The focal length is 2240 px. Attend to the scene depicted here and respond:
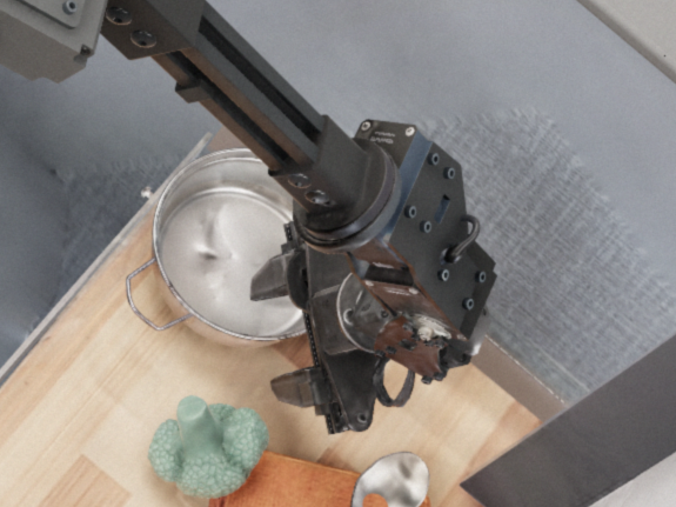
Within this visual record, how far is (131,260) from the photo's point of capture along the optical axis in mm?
1097

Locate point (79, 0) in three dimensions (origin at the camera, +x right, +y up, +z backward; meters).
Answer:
(-0.083, 0.081, -0.716)

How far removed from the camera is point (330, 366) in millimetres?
1016

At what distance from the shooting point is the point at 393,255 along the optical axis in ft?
2.88

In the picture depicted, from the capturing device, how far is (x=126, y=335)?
1.08 m

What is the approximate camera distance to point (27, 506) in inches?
40.50

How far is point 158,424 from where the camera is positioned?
1069 millimetres

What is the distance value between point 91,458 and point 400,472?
15.2 centimetres

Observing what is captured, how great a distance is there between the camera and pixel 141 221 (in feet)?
3.63

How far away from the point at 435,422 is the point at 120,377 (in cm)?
16.4

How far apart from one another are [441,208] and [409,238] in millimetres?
25

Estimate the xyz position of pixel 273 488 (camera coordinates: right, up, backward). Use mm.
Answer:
(-31, -112, -1066)

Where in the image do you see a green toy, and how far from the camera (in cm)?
(199, 435), 102.7 cm

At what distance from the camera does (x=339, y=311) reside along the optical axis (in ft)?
3.19
